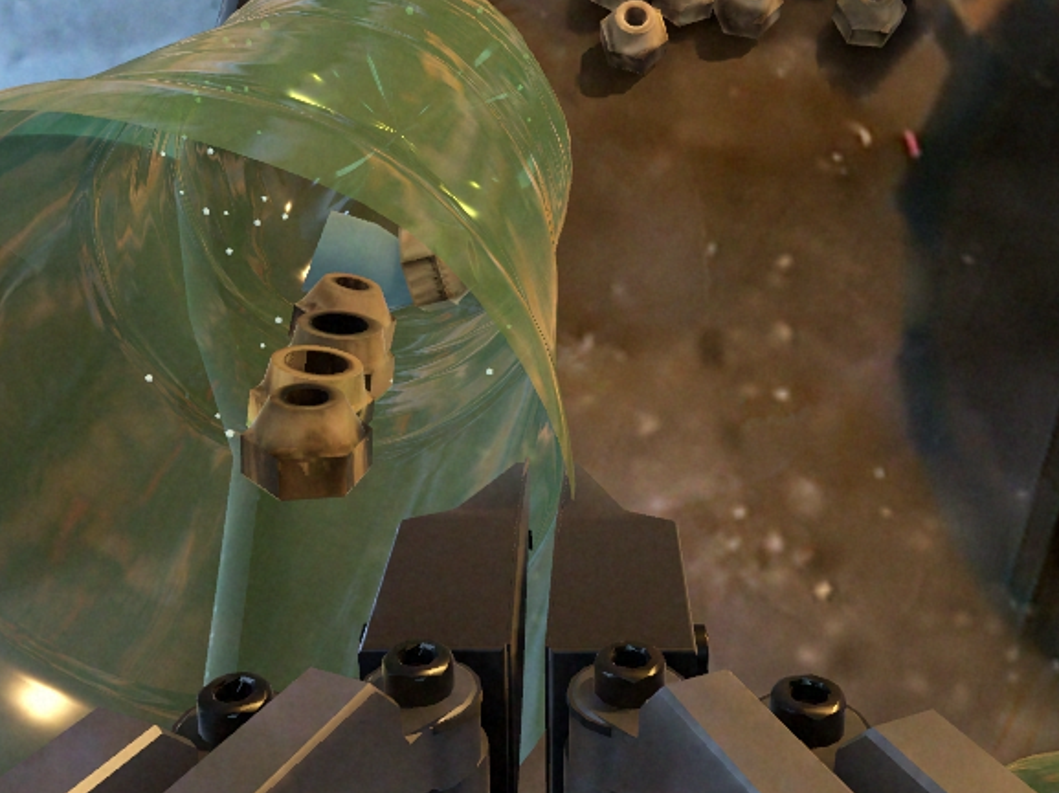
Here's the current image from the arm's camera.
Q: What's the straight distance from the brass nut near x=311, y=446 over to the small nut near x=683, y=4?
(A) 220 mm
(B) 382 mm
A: A
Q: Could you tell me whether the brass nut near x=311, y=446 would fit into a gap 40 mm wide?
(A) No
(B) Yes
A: B
